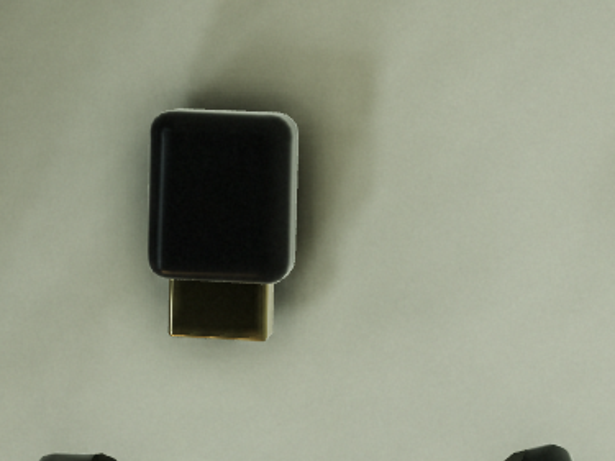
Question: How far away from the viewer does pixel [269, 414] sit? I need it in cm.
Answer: 17.2

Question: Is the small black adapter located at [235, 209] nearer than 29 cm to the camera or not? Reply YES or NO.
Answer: YES

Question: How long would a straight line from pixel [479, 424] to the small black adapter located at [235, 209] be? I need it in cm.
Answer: 4.0

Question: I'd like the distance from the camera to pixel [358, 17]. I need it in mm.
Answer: 163

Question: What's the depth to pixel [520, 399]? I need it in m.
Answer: 0.166

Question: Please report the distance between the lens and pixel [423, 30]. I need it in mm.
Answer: 162

